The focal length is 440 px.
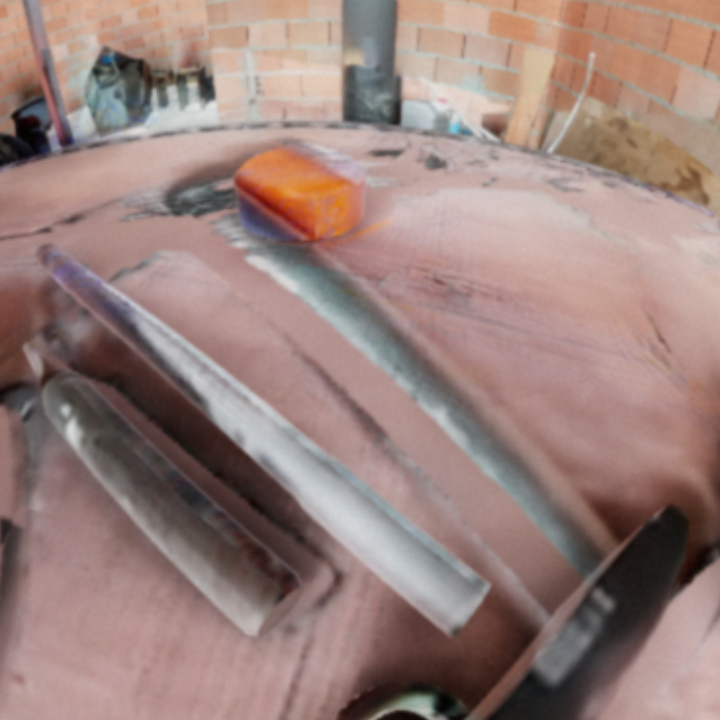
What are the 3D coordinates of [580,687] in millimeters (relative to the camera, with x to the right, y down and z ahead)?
(46, 63, 64)

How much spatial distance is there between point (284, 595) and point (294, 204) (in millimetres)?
171

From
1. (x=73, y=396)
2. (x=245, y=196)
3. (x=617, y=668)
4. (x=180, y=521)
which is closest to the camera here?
(x=617, y=668)

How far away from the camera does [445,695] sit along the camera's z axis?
3.12 inches

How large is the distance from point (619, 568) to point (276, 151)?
25.3cm

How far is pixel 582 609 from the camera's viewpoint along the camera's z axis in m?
0.08

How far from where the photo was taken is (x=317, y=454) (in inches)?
4.18

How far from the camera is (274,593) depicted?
0.290ft

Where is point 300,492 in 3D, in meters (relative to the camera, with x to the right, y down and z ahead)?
(-0.014, 0.031, 0.100)

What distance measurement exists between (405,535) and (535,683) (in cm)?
4.3

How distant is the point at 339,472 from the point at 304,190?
148 mm

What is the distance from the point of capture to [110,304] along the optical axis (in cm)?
15.2

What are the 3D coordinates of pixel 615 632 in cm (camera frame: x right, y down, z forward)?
(5.8, 5.6, 7.3)

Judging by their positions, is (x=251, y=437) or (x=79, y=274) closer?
(x=251, y=437)

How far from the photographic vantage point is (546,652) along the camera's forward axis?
0.231 ft

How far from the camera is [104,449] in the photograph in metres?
0.11

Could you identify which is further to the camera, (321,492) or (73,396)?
(73,396)

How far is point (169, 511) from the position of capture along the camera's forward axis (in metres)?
0.10

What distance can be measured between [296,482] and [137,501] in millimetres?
45

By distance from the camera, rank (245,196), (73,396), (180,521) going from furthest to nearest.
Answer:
1. (245,196)
2. (73,396)
3. (180,521)

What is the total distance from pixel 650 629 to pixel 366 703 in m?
0.07

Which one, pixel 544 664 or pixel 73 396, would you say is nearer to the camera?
pixel 544 664

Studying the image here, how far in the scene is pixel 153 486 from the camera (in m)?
0.10
